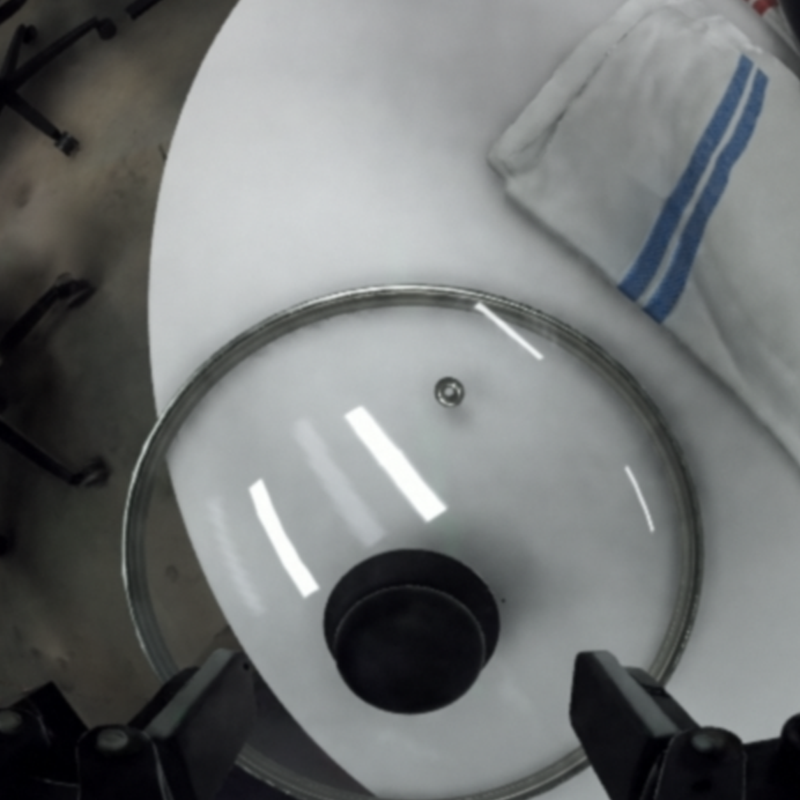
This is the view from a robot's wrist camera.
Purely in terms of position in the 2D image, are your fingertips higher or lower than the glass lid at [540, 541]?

In the 2D image, the fingertips appear lower than the glass lid at [540, 541].

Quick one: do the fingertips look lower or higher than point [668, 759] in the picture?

In the picture, the fingertips appear higher than point [668, 759].

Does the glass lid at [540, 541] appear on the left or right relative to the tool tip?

Looks like right.

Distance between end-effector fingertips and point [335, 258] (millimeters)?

I'd put it at 155 mm.

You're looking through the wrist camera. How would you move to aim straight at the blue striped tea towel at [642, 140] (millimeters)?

106 mm right and 185 mm up in the gripper frame.

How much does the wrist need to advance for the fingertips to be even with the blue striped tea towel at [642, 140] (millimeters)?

I'd say 77 mm.

